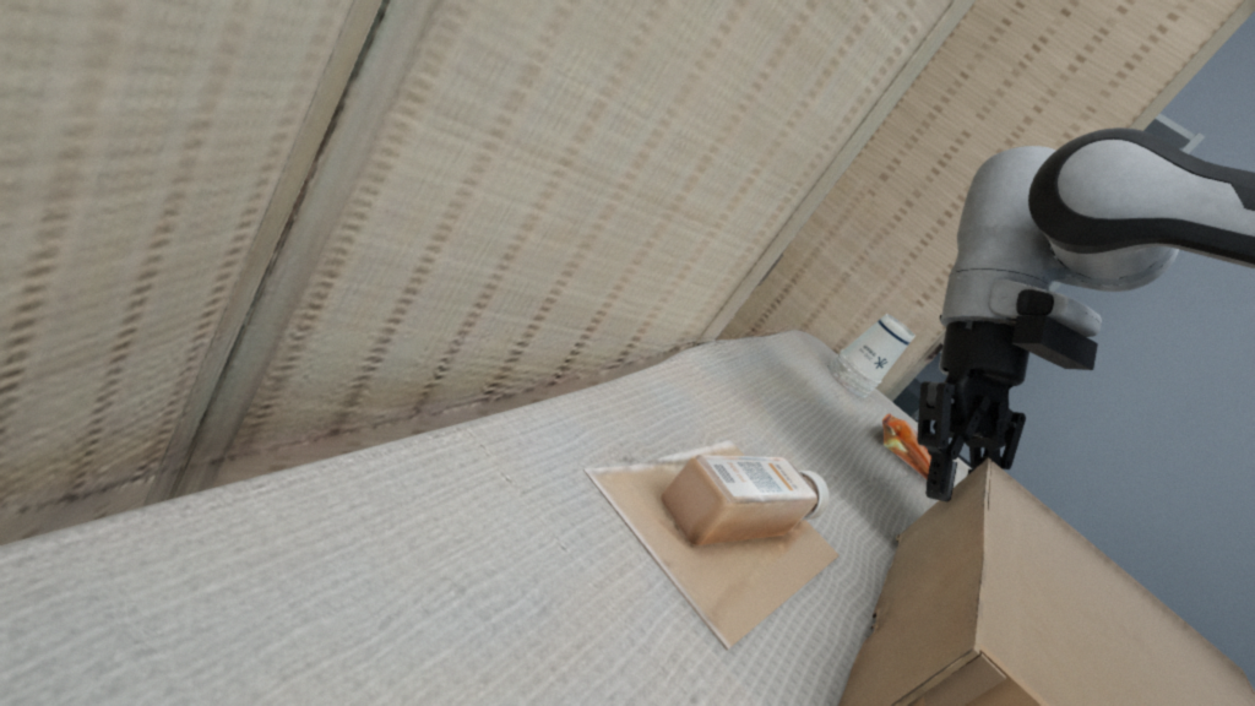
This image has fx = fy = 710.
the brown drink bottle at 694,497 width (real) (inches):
2.4
